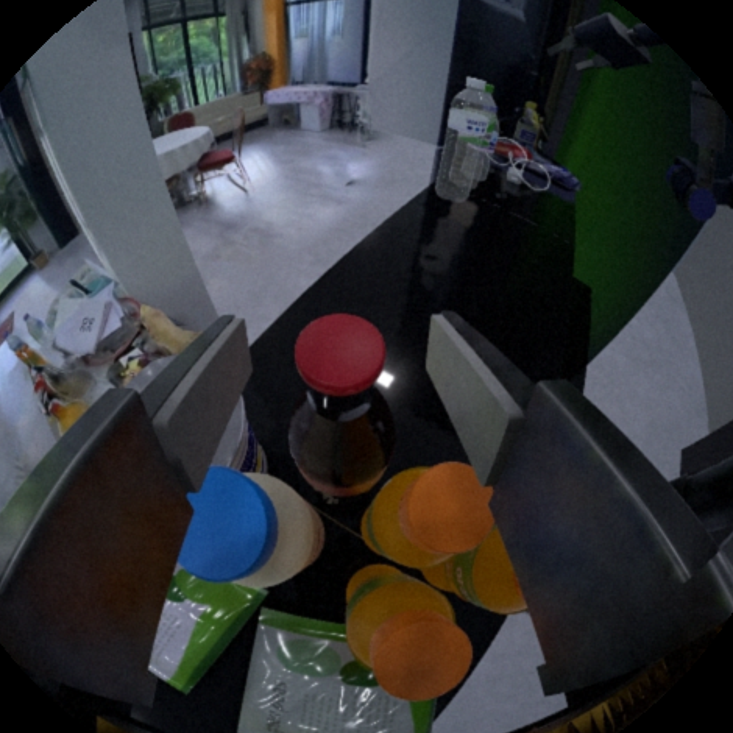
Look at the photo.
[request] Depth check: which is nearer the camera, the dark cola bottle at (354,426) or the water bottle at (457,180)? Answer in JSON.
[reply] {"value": "dark cola bottle"}
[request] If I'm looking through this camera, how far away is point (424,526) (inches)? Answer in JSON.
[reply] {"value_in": 3.5}
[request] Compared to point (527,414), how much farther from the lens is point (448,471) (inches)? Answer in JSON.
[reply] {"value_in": 2.2}
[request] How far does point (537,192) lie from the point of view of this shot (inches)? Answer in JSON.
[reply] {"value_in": 23.7}
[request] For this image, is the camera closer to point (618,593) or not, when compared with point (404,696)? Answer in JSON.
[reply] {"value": true}
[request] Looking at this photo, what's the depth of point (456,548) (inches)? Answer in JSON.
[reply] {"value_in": 3.3}
